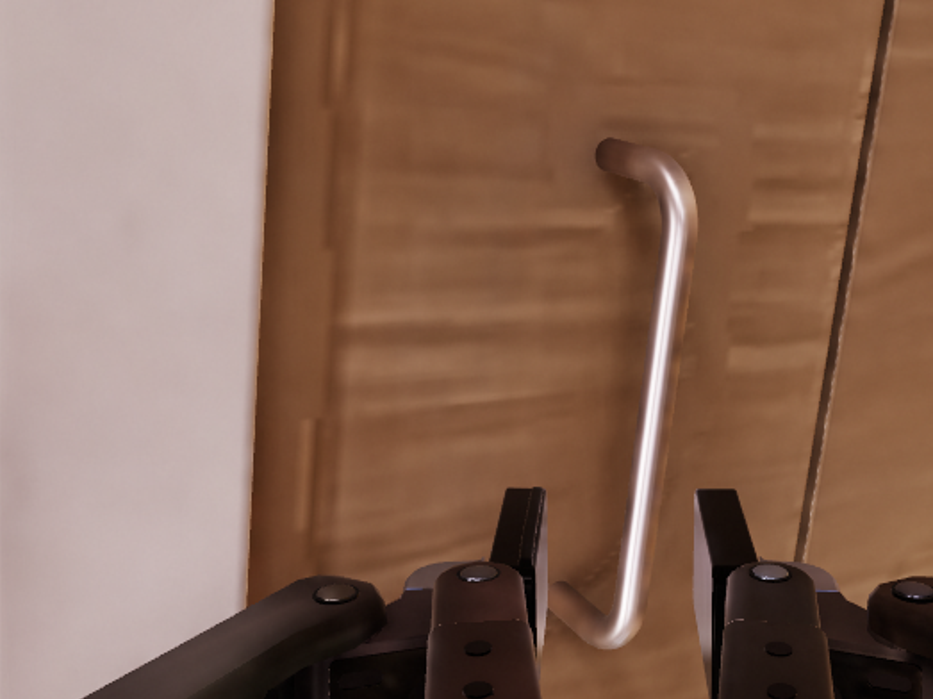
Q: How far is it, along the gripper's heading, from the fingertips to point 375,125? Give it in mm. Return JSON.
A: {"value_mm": 23}
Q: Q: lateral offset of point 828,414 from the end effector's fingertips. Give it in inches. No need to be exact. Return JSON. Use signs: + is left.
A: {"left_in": -2}
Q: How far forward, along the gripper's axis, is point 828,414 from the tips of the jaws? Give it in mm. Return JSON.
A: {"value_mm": 101}
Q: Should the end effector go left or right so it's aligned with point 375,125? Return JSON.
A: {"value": "left"}
